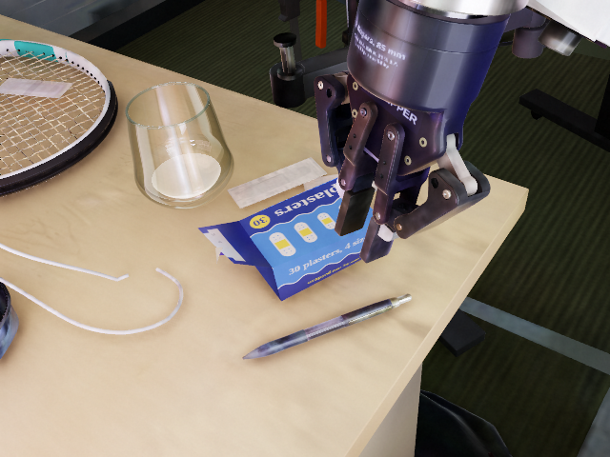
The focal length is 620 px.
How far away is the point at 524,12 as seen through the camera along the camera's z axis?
501mm

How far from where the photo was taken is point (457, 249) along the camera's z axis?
53.1 cm

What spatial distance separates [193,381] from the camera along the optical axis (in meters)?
0.46

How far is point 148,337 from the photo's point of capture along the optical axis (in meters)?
0.49

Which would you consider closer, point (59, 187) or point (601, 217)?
point (59, 187)

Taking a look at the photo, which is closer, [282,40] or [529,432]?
[282,40]

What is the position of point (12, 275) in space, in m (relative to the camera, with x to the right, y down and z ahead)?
(-0.261, 0.042, 0.551)

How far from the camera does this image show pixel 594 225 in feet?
5.28

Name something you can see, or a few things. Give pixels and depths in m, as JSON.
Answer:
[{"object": "tennis racket", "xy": [33, 178], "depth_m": 0.637}, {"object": "pen", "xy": [304, 337], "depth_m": 0.466}, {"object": "plaster", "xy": [265, 186], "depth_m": 0.611}, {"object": "glass", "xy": [172, 158], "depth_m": 0.536}]

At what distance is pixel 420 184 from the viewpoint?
377 millimetres

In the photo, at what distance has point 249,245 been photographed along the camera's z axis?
0.49 m

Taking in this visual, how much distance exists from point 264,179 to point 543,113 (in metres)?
1.50

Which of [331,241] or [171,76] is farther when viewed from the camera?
[171,76]

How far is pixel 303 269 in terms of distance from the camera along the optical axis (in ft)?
1.60

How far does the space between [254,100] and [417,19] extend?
0.47m

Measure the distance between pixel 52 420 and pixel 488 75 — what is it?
205.4 centimetres

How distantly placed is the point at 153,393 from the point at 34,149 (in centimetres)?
37.9

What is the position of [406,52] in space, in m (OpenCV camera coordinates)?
(0.049, -0.084, 0.296)
